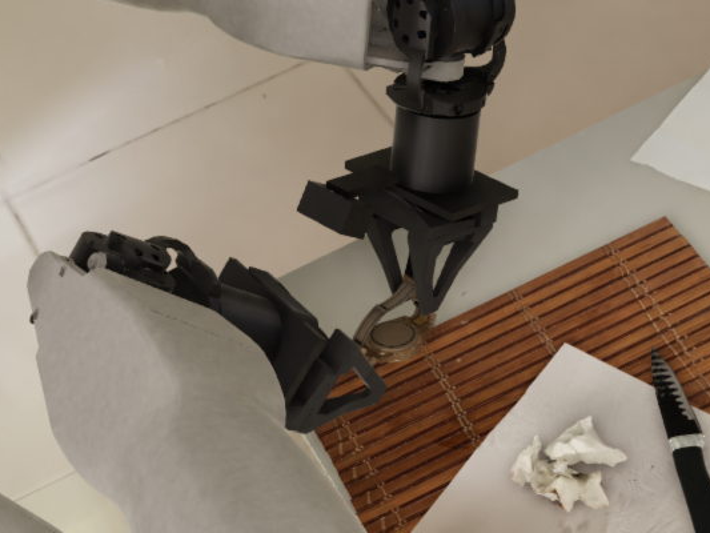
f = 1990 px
Prompt: which is nearer, the black serrated knife @ column 705, row 503 or the point at column 702, row 172
Options: the black serrated knife @ column 705, row 503 | the point at column 702, row 172
Response: the black serrated knife @ column 705, row 503

Prompt: What is the distance between the camera and the point at column 372, row 55?
Options: 0.6 m | 1.3 m
Response: 1.3 m

Prompt: What's the distance from my viewpoint to the crumpled off-white chunk @ column 526, row 465?
Options: 0.9 m | 1.3 m
Response: 1.3 m

Prompt: How far is the point at column 702, row 172 located from the black serrated knife @ column 705, row 503?
Options: 0.5 m | 0.7 m | 0.3 m
Response: 0.3 m

Prompt: Need depth of the point at column 473, row 209 from the camera.
Options: 1.3 m | 0.4 m | 0.9 m | 0.6 m
Response: 1.3 m

Prompt: Estimate the true distance between the crumpled off-white chunk @ column 526, row 465 and the point at column 372, row 284.
Options: 0.1 m | 0.2 m
Response: 0.2 m

